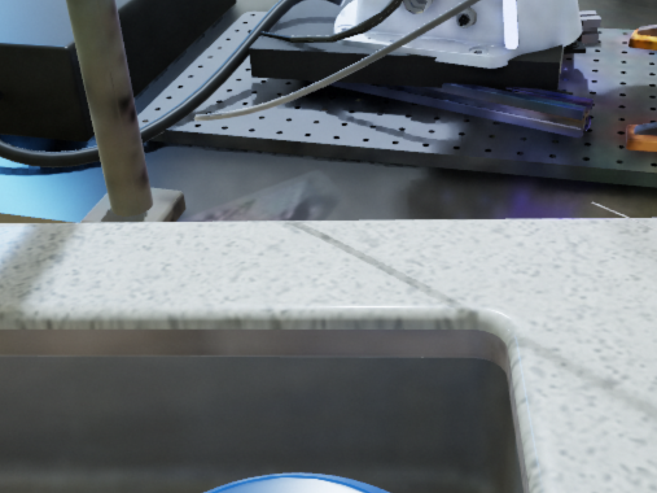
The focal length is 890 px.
Tell me the distance between the surface at (551, 13) and the surface at (393, 485). Give it in cm. Leave out the unit.
43.5
Tell me the distance between the surface at (255, 265) and the surface at (609, 276). Give it in cm. Leave out the unit.
19.2
Tell me the distance between the surface at (467, 337) and the surface at (306, 299). Give it in cm. Leave out the unit.
8.6
Depth estimate for the surface at (467, 337), please. Give it in cm. Leave out the unit.
46.1
What's the camera's distance to the surface at (609, 276) (cm)? Leave out the unit.
47.5
